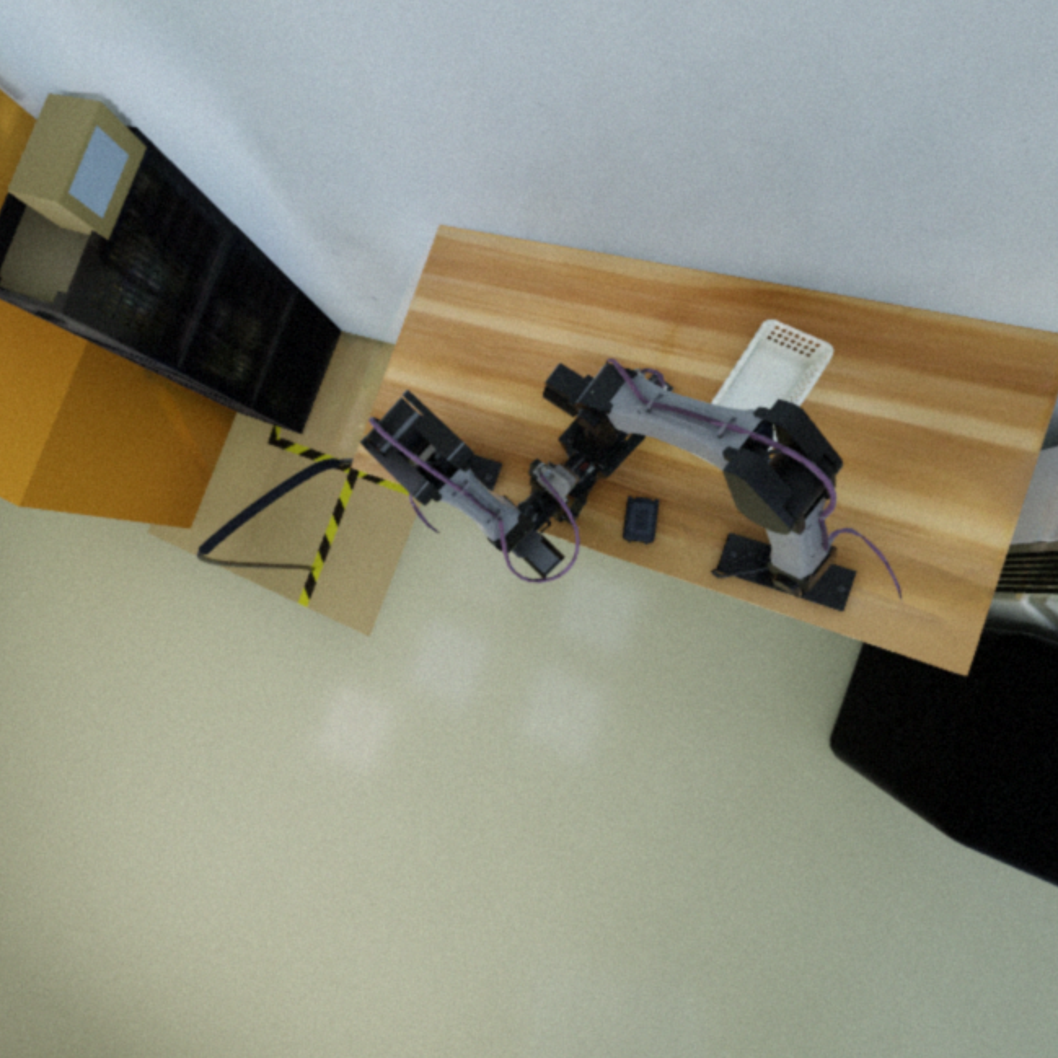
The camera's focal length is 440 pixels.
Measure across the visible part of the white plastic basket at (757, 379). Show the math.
Physical size ≈ 12.5 cm
Edges: (741, 355), (805, 396)
Size in the image = √((805 − 741)² + (396 − 355)²) = 76 px
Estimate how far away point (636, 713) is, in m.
1.504
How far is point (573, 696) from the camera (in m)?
1.553
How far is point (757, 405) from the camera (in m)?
0.836
